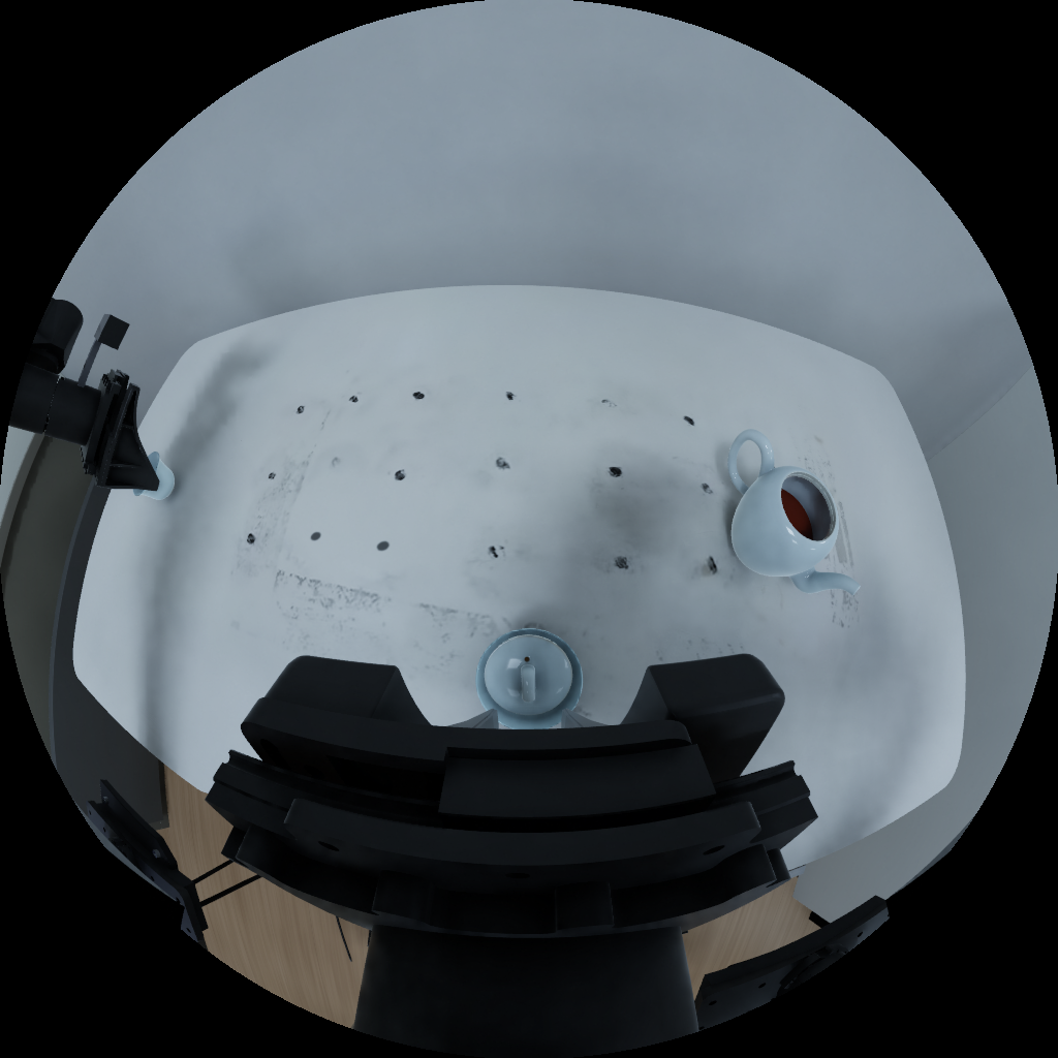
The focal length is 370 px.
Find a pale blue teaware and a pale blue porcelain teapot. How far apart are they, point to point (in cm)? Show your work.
Pale blue teaware: at (532, 671), depth ≈ 16.8 cm
Pale blue porcelain teapot: at (794, 534), depth ≈ 17.3 cm
Gap in the image plane ≈ 16.5 cm
Depth gap = 17.3 − 16.8 = 0.5 cm
Total distance = √(gap in the image plane² + depth gap²) = √(16.5² + 0.5²) = 16.5 cm
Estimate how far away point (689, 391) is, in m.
0.306
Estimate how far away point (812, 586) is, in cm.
19.1
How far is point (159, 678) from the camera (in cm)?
20.7
